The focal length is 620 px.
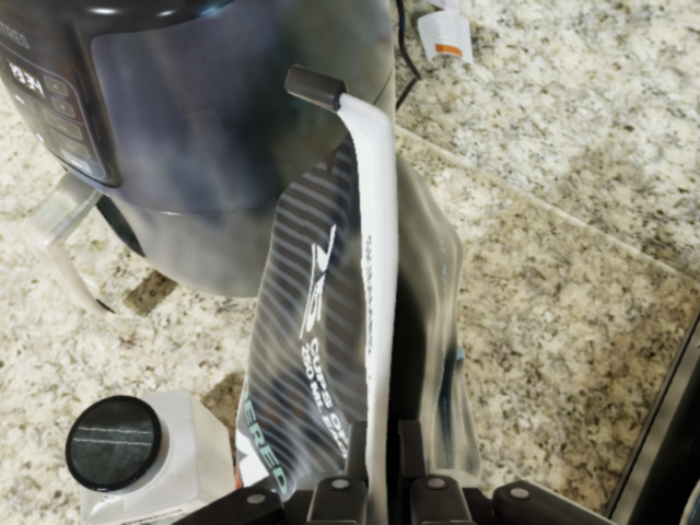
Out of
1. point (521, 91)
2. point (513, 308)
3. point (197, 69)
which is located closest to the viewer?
point (197, 69)

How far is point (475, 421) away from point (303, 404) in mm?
306

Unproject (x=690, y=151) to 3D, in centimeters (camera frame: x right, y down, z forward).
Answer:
(26.1, -8.5, 46.5)

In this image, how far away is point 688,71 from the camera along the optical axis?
416 mm

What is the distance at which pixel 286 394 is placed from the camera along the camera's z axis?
0.881 feet

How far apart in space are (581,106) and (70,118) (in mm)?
375

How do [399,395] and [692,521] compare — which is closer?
[399,395]

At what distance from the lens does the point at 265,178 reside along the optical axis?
412 mm

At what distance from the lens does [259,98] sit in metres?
0.366

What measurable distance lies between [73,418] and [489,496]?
1.163 feet

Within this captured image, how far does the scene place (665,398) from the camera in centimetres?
51.0

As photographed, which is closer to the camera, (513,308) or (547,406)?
(547,406)

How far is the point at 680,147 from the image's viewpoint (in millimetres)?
468

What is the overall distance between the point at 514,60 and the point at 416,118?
0.506ft

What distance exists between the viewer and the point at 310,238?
0.279 meters

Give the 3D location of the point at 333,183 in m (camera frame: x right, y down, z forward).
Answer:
(-0.007, -0.034, 0.269)

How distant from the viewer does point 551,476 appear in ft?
1.649
